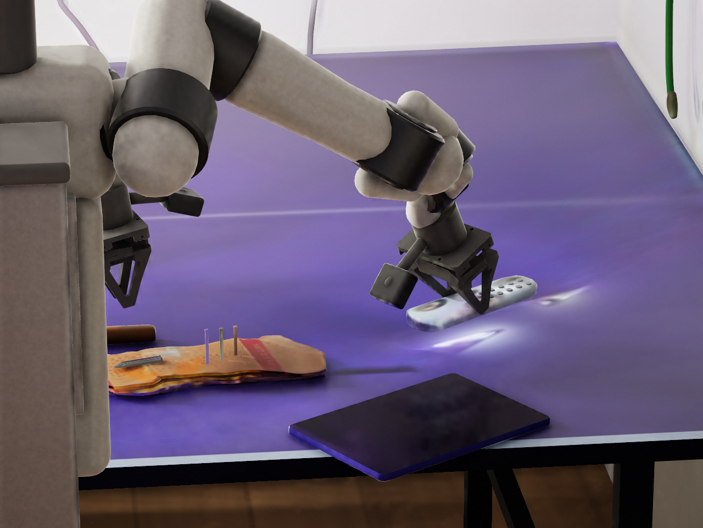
Going straight from the black tablet located at column 466, row 410 to the point at column 157, row 326 covers 0.5 meters.
Seen from the camera, the black tablet located at column 466, row 410 lies at a depth of 3.2 meters.
The distance from the white remote control located at column 502, row 291 to the point at column 10, row 34 is 0.9 meters.
As the crow flies, the point at column 385, row 80 to the point at column 68, row 258 is 1.9 meters.
The distance between the lens and the white remote control located at column 502, row 291 is 3.4 meters.
The estimated depth of the point at column 385, row 80 from the camera is 4.4 meters.
The distance of the point at column 682, row 237 from the point at column 621, row 452 is about 0.7 meters.
